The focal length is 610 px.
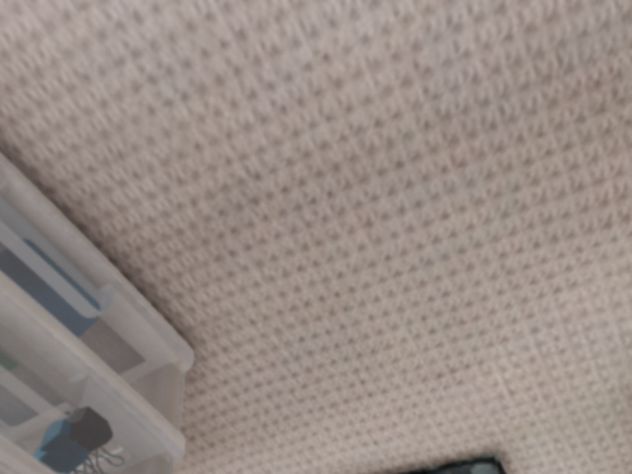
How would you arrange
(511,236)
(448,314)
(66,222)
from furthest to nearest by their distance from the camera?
1. (448,314)
2. (511,236)
3. (66,222)

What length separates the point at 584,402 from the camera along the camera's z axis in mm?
383

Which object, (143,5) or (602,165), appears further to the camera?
(602,165)

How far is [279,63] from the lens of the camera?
0.252 meters

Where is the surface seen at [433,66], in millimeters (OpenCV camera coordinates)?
(45, -66, 260)

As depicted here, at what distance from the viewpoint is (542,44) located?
0.260 m

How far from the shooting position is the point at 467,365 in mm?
358

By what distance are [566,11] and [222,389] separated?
9.81 inches

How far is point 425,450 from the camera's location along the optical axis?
15.79 inches

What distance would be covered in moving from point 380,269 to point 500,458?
185mm

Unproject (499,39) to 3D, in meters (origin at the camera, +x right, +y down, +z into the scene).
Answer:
(0.068, -0.074, 0.257)

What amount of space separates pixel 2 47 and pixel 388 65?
152 mm

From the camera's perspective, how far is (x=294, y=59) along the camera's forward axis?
252 mm

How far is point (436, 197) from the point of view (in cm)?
29.4

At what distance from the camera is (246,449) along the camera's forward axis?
39.2 cm

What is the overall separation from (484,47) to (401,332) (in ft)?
0.491

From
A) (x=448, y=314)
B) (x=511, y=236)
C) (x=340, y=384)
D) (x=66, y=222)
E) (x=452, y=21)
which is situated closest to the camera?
(x=452, y=21)

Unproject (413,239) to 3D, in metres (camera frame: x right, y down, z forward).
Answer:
(0.046, 0.002, 0.306)

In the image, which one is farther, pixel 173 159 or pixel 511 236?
pixel 511 236

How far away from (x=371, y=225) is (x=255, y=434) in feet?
0.554

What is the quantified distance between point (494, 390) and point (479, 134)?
6.59 inches

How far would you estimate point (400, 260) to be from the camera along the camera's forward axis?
31.2 centimetres

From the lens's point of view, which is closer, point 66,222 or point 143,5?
point 143,5
